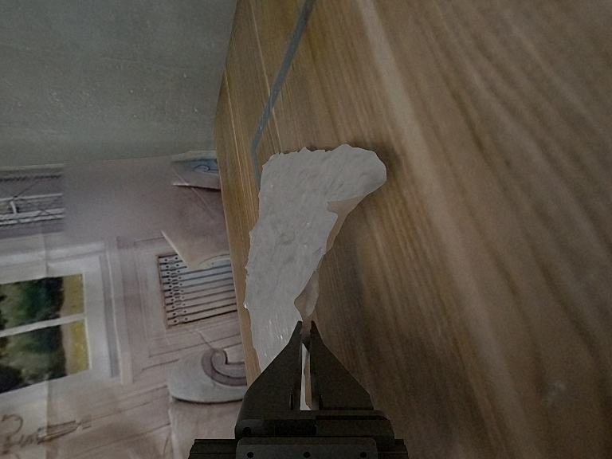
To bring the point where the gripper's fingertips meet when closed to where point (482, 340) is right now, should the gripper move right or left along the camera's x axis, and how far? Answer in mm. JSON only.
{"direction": "right", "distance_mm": 77}

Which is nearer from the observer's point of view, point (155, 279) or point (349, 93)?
point (349, 93)

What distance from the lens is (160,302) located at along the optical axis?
0.60m

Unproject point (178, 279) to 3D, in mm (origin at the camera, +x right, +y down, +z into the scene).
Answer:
(-245, 96, 631)

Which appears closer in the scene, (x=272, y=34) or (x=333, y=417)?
(x=333, y=417)

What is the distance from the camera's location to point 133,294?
0.60m

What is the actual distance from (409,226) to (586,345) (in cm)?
9.0

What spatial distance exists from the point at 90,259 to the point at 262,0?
51.3cm

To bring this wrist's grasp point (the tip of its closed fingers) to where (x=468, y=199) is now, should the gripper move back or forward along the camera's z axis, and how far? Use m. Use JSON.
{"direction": "back", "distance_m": 0.064}

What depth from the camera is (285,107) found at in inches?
13.27

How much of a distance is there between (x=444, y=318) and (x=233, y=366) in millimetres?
526

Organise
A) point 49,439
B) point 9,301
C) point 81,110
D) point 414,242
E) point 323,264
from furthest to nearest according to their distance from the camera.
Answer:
1. point 81,110
2. point 9,301
3. point 49,439
4. point 323,264
5. point 414,242

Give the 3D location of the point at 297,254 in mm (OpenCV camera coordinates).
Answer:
(-7, 21, 271)

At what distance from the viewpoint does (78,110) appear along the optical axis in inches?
24.53

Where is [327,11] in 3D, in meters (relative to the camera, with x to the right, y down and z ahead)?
(0.016, -0.166, 0.250)

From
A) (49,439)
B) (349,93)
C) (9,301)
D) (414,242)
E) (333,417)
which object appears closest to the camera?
(333,417)

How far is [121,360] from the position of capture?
0.55m

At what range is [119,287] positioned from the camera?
1.958 feet

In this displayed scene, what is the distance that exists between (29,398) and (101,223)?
11.45 inches

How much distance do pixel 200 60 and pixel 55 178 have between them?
343 millimetres

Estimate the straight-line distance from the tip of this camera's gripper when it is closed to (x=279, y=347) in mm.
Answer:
97

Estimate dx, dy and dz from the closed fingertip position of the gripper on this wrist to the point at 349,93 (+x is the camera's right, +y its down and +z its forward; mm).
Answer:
(30, -159, 18)

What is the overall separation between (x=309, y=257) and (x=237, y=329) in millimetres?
429

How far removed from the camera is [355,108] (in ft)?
0.73

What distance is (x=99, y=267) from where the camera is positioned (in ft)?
1.96

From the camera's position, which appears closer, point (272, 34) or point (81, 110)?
point (272, 34)

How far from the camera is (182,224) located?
65.6 cm
